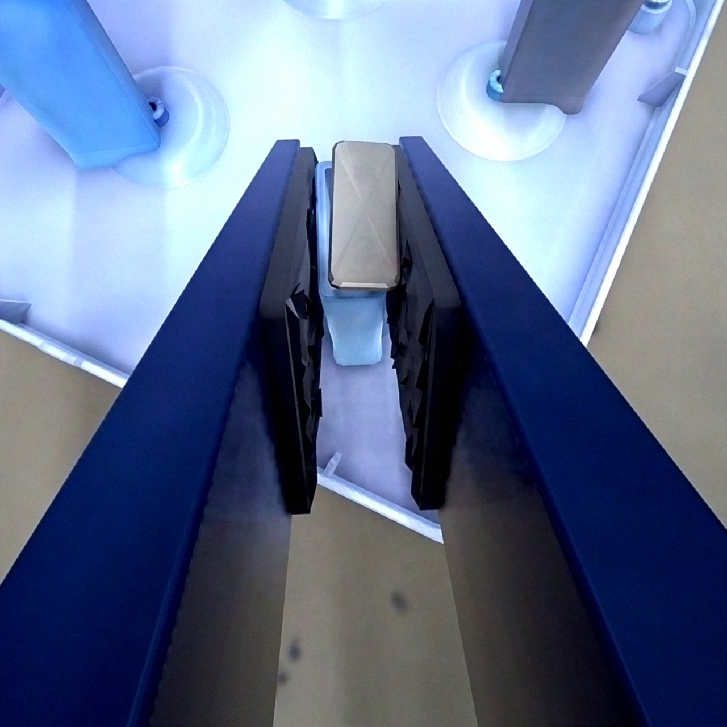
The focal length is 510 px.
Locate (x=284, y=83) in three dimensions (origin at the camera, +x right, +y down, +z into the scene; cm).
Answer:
(-1.9, -6.6, 11.9)

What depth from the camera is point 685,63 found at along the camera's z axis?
0.113m

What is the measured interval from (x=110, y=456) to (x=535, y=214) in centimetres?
10.8

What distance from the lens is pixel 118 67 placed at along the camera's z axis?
9.5 centimetres

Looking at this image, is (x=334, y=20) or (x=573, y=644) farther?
(x=334, y=20)

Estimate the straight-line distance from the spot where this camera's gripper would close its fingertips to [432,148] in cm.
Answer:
4.2

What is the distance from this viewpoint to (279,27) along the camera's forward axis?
12.2 centimetres

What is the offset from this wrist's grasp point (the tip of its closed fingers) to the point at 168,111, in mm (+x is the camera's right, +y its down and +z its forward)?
(-42, -33, 28)

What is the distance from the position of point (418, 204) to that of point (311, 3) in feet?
0.316

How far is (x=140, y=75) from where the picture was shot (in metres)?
0.118

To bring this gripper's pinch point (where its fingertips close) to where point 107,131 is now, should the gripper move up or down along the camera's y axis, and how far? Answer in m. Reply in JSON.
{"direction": "up", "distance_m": 0.024}

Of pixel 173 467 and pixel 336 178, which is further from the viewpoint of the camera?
pixel 336 178

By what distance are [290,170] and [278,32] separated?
0.079 meters

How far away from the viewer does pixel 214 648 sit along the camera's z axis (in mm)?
24

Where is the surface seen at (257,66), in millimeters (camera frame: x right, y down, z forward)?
(-25, -70, 120)

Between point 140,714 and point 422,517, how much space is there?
8.9cm

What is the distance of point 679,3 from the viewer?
0.123 m

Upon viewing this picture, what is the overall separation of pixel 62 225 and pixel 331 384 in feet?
0.229

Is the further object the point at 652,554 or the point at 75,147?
the point at 75,147

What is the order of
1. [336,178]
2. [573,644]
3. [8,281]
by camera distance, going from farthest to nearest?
[8,281] > [336,178] > [573,644]

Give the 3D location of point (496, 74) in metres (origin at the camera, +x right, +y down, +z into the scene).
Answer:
(0.029, -0.064, 0.112)

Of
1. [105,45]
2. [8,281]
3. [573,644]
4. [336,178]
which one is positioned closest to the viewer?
[573,644]

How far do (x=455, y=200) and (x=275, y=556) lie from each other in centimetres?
4.0

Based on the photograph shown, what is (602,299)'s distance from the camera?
98 millimetres

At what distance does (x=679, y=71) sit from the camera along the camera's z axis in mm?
108

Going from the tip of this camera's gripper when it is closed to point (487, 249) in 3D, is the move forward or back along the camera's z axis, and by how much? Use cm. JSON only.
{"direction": "back", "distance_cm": 4.2}

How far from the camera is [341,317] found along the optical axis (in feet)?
0.242
